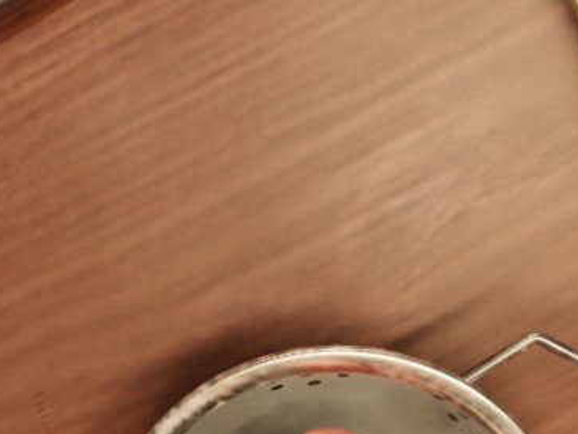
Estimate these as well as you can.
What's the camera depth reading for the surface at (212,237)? Approx. 22.1 cm
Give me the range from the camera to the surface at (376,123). Approx. 21.5 cm
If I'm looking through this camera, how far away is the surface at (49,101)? Approx. 21.8 cm
